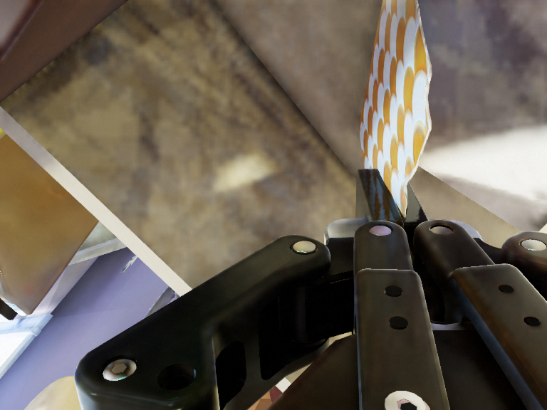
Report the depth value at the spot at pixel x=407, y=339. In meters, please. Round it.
~0.09m

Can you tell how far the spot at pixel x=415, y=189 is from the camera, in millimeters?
~216mm

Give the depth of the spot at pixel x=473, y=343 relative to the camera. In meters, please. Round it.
~0.10m

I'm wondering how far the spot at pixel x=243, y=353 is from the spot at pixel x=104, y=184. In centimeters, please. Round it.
~7cm

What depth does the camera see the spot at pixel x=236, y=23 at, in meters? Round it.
~0.20m

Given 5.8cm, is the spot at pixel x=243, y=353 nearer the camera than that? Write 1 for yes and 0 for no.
0

